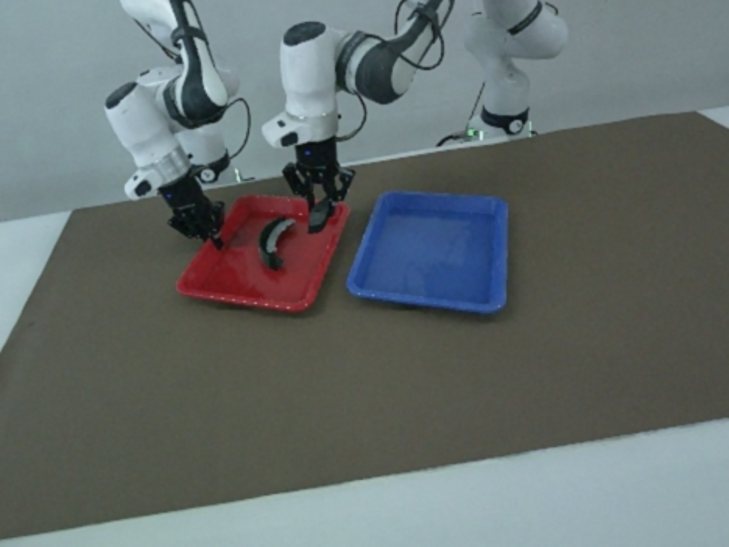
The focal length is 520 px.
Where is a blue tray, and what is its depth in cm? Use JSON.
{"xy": [432, 250], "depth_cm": 99.1}
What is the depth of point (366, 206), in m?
1.15
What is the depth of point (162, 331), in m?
0.90
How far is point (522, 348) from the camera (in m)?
0.78
